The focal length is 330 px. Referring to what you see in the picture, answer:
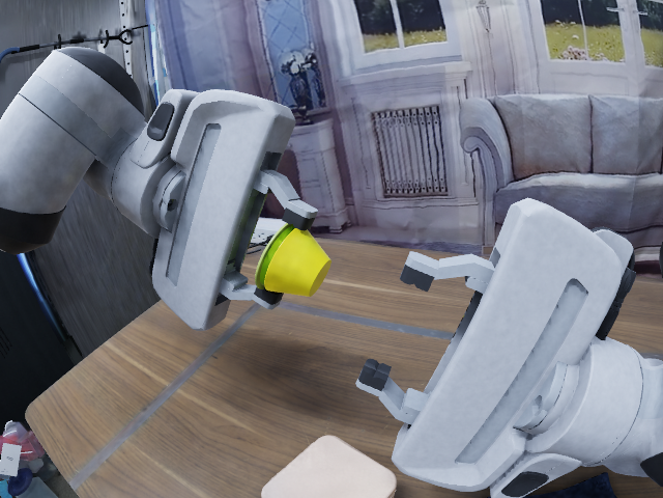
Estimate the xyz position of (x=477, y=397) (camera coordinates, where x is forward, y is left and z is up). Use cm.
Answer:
(16.9, -8.5, -8.7)

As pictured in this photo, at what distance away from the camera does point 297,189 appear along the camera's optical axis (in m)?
0.803

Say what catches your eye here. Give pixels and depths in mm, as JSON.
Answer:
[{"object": "yellow cup", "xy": [291, 275], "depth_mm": 219}]

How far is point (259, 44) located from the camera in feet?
2.097

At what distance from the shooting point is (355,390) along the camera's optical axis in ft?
1.338

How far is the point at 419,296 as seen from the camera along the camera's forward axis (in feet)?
1.910

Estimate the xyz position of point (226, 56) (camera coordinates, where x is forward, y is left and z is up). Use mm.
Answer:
(687, 255, 465)

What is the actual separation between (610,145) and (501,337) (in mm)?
558

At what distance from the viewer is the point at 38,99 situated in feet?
0.512

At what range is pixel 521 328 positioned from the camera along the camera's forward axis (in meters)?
0.154

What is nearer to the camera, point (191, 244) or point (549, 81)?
point (191, 244)

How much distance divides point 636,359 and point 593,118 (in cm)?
51.7

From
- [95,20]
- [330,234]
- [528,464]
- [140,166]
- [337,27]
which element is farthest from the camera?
[95,20]

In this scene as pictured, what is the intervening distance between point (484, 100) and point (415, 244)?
34.8 centimetres

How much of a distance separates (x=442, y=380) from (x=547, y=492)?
0.808 ft

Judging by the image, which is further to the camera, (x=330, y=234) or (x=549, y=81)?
(x=330, y=234)

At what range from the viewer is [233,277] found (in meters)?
0.262

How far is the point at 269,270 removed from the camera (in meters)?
0.217
